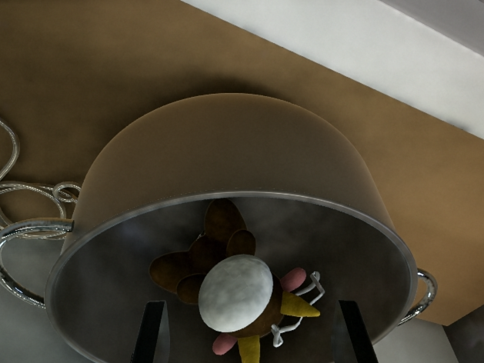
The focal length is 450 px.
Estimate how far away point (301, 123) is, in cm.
13.6
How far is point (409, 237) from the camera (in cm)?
22.7
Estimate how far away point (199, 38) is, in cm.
14.6
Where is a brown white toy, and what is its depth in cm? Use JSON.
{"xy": [236, 272], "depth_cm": 16.4}
